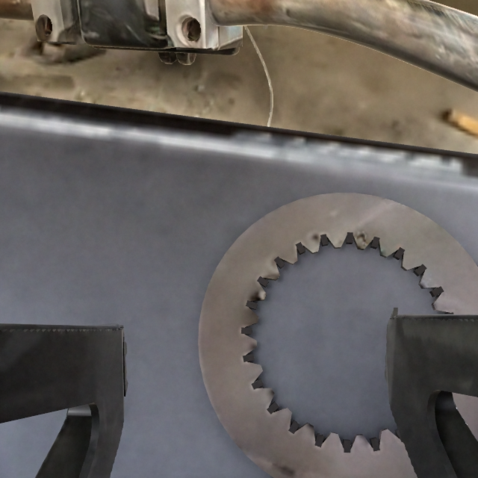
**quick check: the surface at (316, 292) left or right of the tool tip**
Should be right.

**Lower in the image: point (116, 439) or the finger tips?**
Point (116, 439) is lower in the image.

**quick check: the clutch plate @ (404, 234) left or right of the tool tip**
Should be right.

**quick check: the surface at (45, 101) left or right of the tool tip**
Should be left.

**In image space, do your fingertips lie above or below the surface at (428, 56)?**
In the picture, the fingertips are below the surface at (428, 56).

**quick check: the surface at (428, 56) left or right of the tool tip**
Should be right.

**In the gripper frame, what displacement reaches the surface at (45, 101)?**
Move 0.076 m left, 0.054 m up and 0.103 m forward.

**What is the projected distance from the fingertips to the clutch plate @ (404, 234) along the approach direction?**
0.075 m in the pointing direction.

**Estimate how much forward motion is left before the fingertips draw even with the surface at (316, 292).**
I'd say 0.071 m.

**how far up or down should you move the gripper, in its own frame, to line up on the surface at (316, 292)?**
Move the gripper 0.011 m down.

